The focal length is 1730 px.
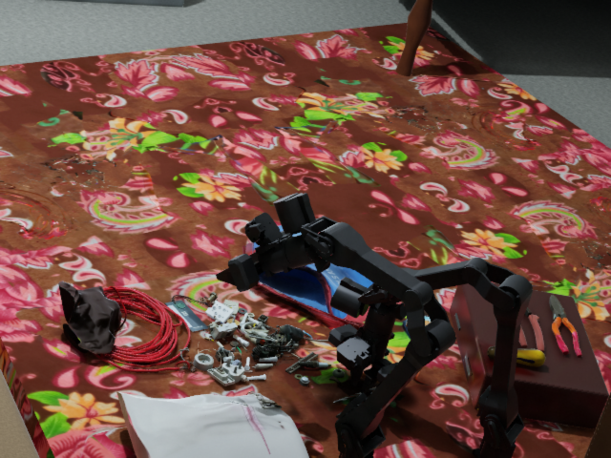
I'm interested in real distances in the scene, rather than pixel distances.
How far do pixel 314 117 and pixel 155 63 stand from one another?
0.455 m

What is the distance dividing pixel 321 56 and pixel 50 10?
77.6 cm

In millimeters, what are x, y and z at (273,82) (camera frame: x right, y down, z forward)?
(-87, -399, 4721)

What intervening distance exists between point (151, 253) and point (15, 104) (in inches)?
26.81

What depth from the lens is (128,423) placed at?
3.111 metres

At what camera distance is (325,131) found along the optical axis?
14.894ft

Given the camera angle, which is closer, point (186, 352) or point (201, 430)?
point (201, 430)

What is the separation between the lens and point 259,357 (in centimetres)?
353.8

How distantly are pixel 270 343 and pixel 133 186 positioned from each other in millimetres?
671

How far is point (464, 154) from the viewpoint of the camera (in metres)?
4.627

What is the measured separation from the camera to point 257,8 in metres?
5.159

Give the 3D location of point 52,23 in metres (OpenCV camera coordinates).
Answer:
(-0.687, -0.560, 4.716)

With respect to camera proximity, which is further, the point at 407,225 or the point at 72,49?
the point at 72,49

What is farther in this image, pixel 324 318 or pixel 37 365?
pixel 324 318

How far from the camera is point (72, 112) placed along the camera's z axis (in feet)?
14.053

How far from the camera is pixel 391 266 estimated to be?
3096mm

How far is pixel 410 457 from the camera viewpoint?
11.103 ft
